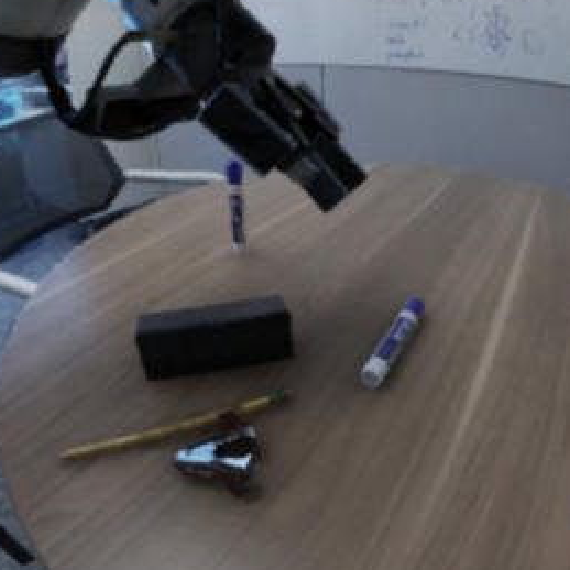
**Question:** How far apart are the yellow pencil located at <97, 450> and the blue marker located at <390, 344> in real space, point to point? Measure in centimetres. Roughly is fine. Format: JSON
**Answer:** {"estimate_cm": 24}

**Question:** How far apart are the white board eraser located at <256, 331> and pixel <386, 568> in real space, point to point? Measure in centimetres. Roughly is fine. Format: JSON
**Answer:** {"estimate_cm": 21}

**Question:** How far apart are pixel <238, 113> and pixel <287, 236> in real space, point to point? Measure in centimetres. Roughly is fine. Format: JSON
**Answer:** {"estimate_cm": 34}

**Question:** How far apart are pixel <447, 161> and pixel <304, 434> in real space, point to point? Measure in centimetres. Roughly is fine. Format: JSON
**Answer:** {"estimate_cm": 106}

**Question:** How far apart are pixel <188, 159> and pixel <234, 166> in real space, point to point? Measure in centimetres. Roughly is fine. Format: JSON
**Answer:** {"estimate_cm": 158}

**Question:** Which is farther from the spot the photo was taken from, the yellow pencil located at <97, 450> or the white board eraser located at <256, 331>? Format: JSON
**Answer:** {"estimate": "white board eraser"}

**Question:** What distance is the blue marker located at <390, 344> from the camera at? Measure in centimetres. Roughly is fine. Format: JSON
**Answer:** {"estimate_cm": 36}

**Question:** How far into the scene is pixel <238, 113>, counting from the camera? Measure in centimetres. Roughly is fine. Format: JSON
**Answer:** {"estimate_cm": 25}

